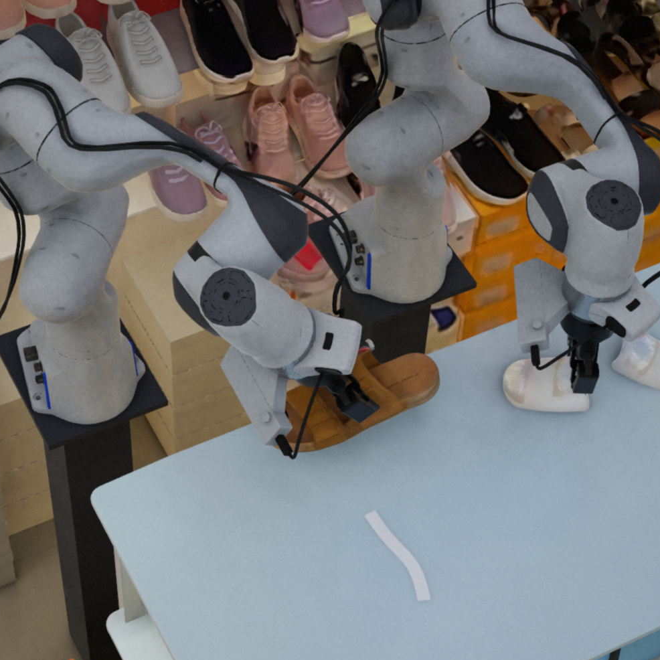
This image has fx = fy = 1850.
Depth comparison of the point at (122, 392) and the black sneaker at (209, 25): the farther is the black sneaker at (209, 25).
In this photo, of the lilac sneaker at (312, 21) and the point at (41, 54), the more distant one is the lilac sneaker at (312, 21).
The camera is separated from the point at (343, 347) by 2.19m.
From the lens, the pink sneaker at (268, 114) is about 3.63m away.
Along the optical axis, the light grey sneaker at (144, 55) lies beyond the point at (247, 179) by 1.12m.
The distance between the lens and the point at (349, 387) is 2.33m.
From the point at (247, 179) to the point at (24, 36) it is 0.40m.
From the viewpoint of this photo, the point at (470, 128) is 2.81m away.
